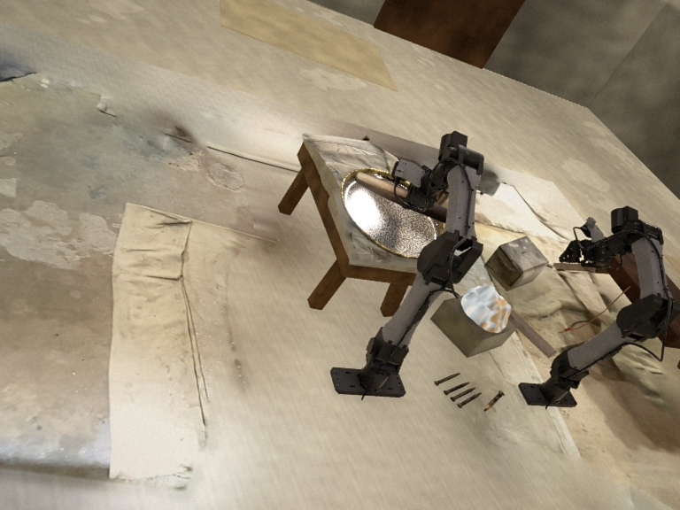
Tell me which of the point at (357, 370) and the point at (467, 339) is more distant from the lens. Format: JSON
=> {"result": "point at (467, 339)"}
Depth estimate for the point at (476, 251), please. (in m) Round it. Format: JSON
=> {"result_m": 1.3}
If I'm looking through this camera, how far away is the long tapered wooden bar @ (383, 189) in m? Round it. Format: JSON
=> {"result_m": 1.6}
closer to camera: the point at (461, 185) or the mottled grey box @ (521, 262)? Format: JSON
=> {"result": "point at (461, 185)"}
